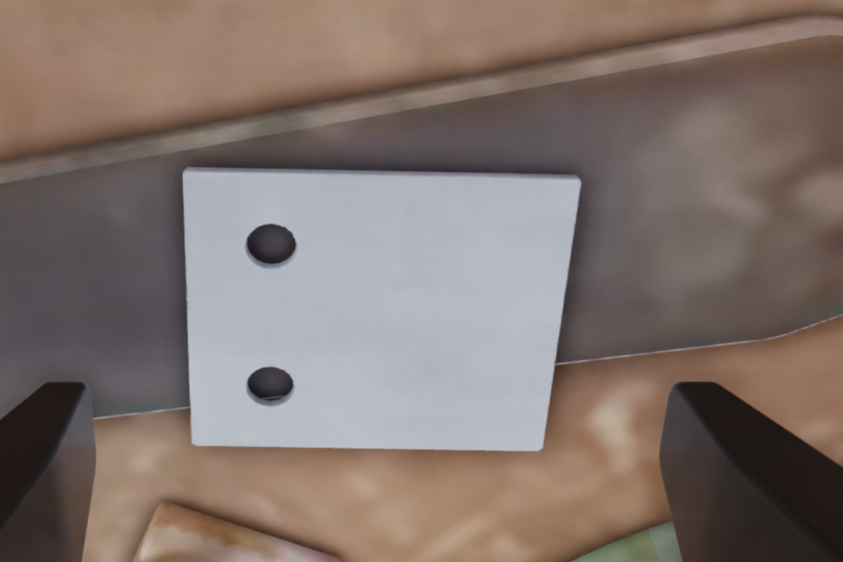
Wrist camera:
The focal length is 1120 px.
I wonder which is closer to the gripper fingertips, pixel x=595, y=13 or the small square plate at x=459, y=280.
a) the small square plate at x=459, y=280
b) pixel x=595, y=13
a)
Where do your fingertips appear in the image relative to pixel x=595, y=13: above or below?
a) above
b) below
b)
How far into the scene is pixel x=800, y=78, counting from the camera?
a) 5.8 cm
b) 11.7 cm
b)
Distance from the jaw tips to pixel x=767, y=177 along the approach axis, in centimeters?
1.9 cm
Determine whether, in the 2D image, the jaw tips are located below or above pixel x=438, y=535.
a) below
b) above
b)
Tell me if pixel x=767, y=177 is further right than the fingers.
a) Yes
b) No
a)
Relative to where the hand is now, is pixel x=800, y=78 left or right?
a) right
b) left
a)
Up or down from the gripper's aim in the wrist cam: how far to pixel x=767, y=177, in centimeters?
up by 1.9 cm
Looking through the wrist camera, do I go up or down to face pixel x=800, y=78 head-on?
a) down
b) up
b)
